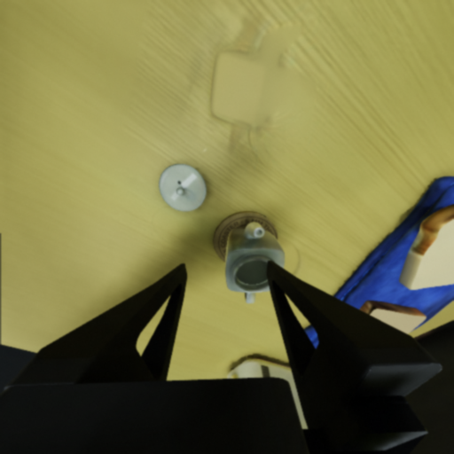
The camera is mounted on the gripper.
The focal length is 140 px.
The gray teapot lid sits 9.8 centimeters from the gripper's fingertips.
The forward offset of the point at (191, 288) from the gripper's fingertips along the tool axis is 9.4 centimeters.
To line up with the point at (142, 113), the gripper must shift left.
Measured left/right from the fingertips, the point at (191, 288) sits 6.1 centimeters left.
Before approaching the point at (115, 25), the arm must first move 9.1 centimeters left and 17.9 centimeters up.
